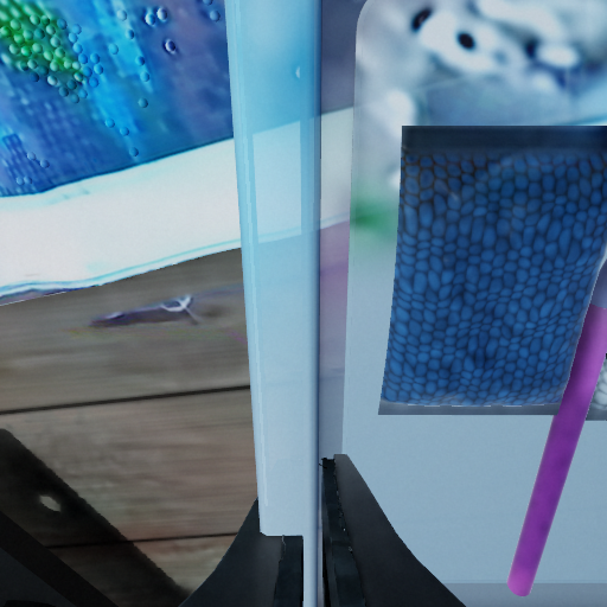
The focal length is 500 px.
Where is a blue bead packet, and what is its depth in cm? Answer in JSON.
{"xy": [486, 224], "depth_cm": 9.7}
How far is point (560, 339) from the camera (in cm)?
10.9
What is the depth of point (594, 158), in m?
0.096
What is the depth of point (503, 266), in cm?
10.0
